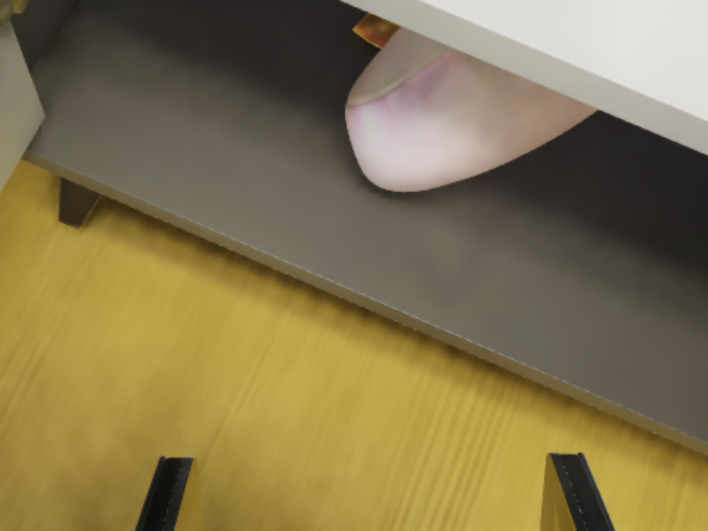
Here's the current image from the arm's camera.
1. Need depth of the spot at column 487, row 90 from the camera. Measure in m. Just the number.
0.370
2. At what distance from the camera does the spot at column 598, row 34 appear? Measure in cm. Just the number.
27.3
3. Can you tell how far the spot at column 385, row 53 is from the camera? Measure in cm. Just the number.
42.1
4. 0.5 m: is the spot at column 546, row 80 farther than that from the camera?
Nope
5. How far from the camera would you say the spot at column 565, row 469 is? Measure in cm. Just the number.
15.7
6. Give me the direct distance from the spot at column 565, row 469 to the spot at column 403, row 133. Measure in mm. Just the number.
259
